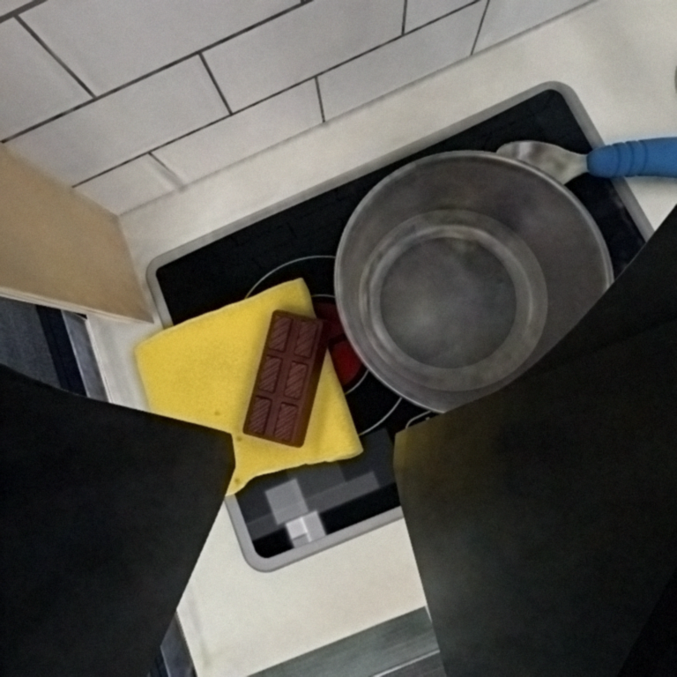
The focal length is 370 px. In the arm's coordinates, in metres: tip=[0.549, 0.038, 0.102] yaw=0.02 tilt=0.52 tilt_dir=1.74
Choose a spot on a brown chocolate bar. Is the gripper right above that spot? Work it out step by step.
Brown chocolate bar: at (294, 388)
Where the gripper would land: (339, 415)
Offset right in the image ≈ -0.023 m
Offset up in the image ≈ 0.015 m
Image right, in the arm's axes = (cos(yaw), sin(yaw)) = (cos(0.02), sin(0.02)) = (1.000, 0.020)
Image up, in the arm's axes = (-sin(yaw), cos(yaw)) = (-0.020, 1.000)
Move = offset right × image right + offset up × image up = -0.023 × (1.000, 0.020) + 0.015 × (-0.020, 1.000) = (-0.023, 0.015) m
New position = tip + move = (0.549, 0.038) + (-0.023, 0.015) = (0.526, 0.053) m
Length of the move = √((-0.023)² + 0.015²) = 0.027 m
Lined up (within 0.02 m)? 0.027 ≥ 0.02, so no
